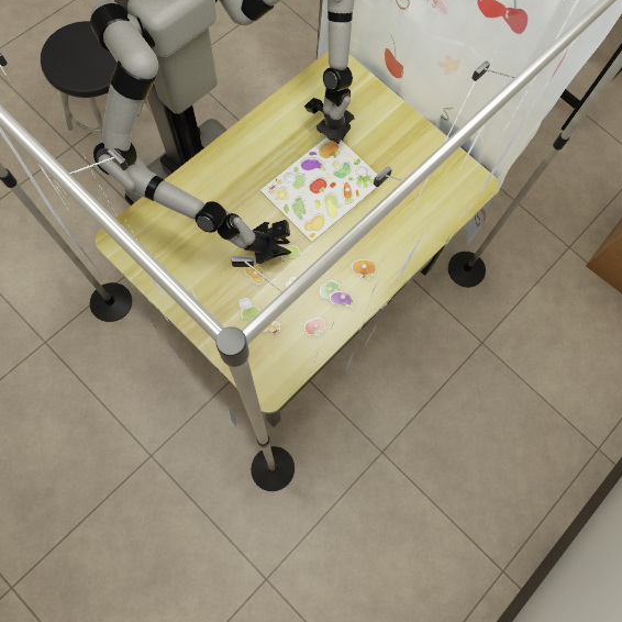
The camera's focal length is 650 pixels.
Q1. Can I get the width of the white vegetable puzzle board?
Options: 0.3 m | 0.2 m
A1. 0.3 m

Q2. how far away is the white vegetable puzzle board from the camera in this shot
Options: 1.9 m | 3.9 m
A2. 1.9 m

